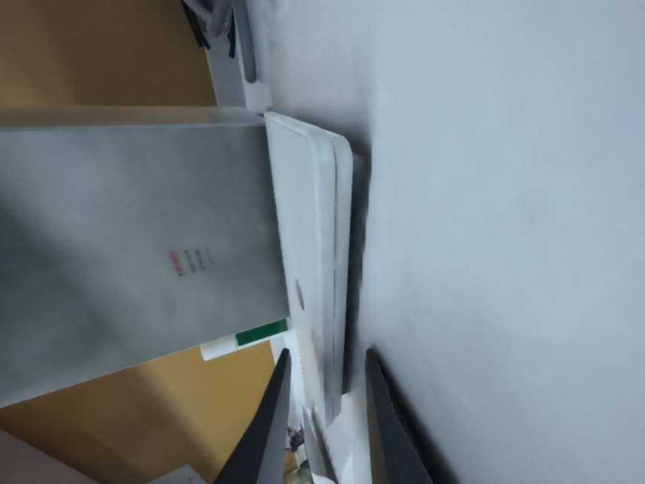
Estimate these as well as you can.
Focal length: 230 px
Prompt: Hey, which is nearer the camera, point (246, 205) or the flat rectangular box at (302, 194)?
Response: The flat rectangular box at (302, 194)

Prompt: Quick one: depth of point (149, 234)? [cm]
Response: 15.2 cm

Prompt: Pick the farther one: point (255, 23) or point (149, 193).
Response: Point (255, 23)

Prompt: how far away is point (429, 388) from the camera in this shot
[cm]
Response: 7.3 cm

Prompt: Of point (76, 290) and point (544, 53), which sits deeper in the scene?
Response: Point (76, 290)

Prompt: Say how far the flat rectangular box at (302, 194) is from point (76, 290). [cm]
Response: 16.8 cm

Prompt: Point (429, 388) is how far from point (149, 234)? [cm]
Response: 17.0 cm

